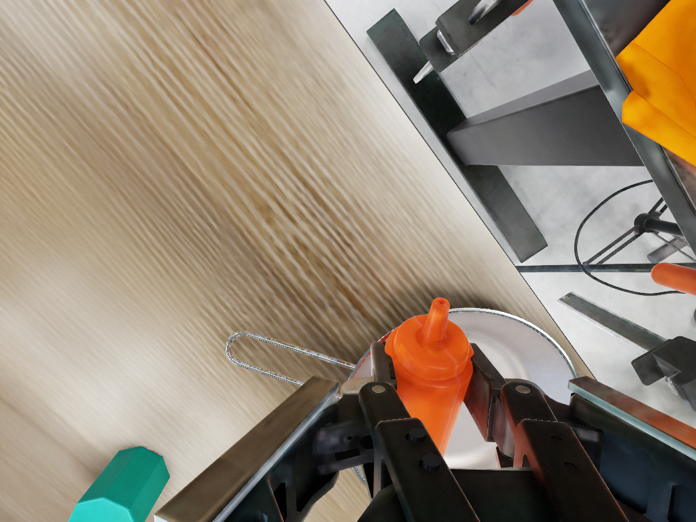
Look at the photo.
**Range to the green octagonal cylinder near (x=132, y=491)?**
Its depth is about 226 mm.

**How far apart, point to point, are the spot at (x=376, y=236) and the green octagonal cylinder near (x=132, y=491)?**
203 mm or so.

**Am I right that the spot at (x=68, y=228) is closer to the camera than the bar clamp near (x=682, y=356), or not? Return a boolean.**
True

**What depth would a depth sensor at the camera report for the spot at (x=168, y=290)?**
About 228 mm from the camera.

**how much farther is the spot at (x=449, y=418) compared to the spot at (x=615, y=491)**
Around 47 mm deeper.

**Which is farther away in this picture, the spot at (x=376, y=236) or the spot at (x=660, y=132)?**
The spot at (x=376, y=236), by depth.

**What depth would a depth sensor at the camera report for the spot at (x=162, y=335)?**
I'd estimate 235 mm.

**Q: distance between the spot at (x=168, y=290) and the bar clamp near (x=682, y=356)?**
Estimated: 329 mm.

